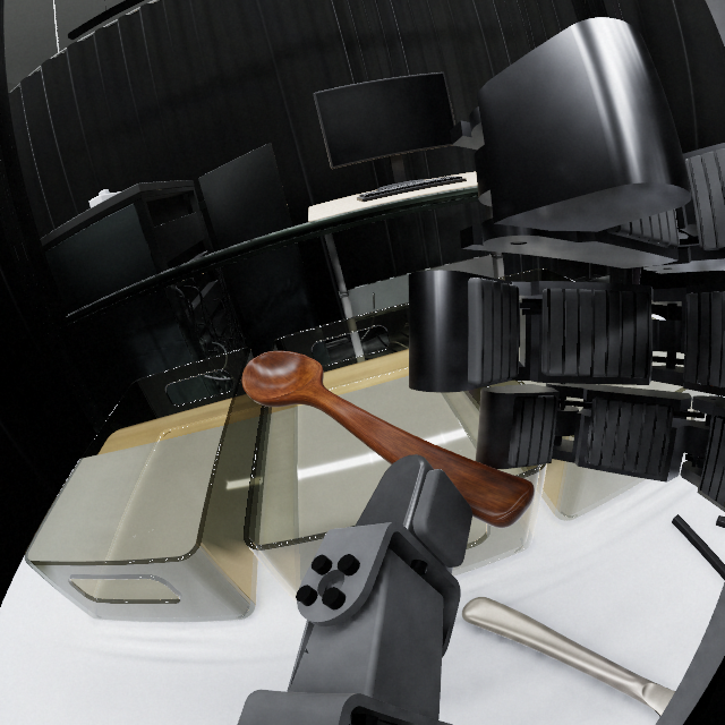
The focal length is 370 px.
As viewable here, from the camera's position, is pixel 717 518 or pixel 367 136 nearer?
pixel 717 518

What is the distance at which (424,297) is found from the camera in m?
0.07

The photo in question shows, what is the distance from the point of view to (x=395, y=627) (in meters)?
0.05

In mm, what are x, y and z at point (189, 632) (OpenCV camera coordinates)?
(-113, 177, 180)

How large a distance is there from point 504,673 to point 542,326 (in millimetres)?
174

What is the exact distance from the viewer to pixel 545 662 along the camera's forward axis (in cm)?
12.9

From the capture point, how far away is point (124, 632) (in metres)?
0.18

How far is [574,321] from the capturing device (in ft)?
0.25

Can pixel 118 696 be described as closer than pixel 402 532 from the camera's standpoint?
No

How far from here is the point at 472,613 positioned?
0.16 metres

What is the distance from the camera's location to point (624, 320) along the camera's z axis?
0.237 ft

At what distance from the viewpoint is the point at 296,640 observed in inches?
6.81

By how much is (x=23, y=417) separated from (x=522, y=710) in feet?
5.31

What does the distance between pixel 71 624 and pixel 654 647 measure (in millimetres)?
391

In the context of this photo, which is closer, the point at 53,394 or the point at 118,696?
the point at 118,696

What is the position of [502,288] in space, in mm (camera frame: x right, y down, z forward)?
(29, -15, 72)

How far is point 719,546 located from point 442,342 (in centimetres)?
24.9
